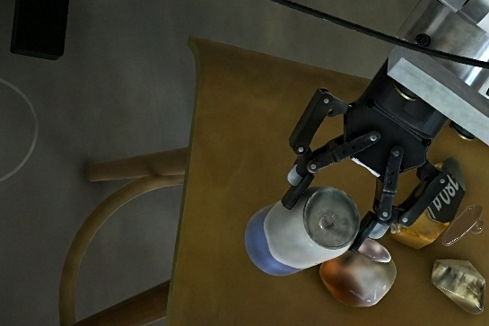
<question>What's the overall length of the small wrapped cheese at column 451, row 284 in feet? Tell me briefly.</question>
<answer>0.2 feet.</answer>
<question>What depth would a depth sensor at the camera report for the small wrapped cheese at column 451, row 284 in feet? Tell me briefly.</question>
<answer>7.3 feet from the camera.</answer>
